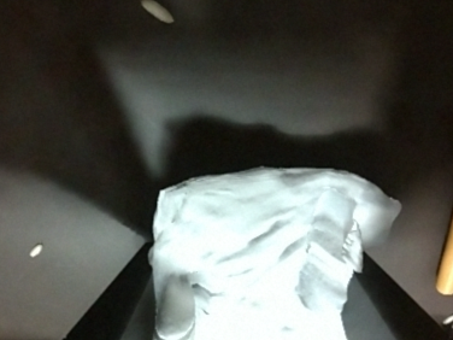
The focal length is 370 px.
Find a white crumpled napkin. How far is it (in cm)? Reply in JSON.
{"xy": [256, 235], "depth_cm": 8.7}
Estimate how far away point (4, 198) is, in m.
0.10
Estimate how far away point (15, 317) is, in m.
0.13
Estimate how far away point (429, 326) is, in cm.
7.3
